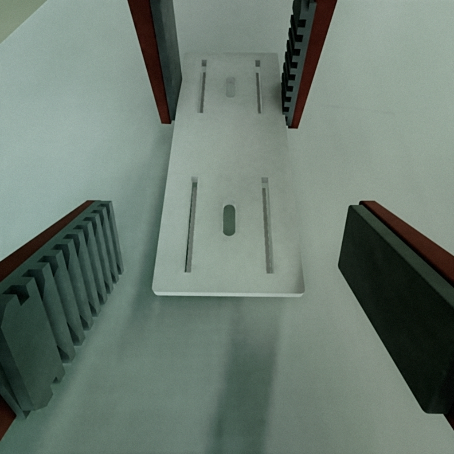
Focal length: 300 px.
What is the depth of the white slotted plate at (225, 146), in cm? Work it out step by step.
Real size ~ 4.0 cm
Opposite edges: (168, 173), (291, 174)
Apparent size = sqrt((291 - 168)**2 + (174 - 173)**2) = 123 px
Depth = focal length * real size / apparent size = 300 * 4.0 / 123 = 9.8 cm
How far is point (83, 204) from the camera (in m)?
0.072
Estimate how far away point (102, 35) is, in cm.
20.3
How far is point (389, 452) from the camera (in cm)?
9.1
